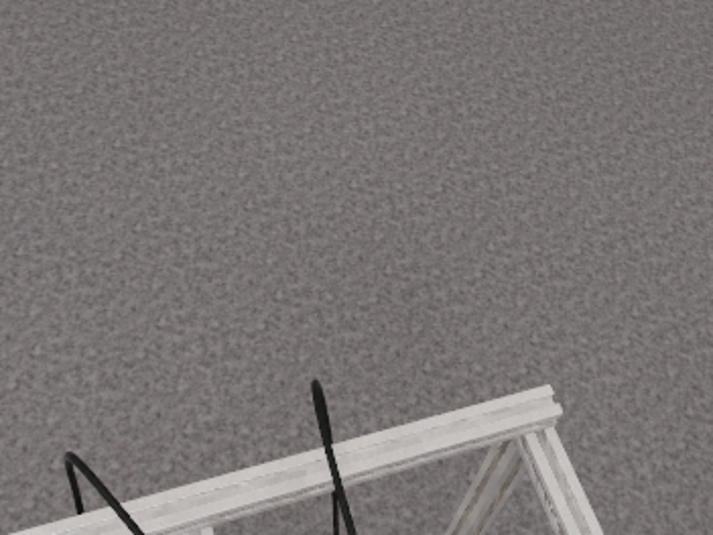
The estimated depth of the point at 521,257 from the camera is 1.33 m.
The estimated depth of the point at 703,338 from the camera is 1.28 m.
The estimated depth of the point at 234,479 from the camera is 0.49 m.
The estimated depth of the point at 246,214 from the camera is 1.33 m.
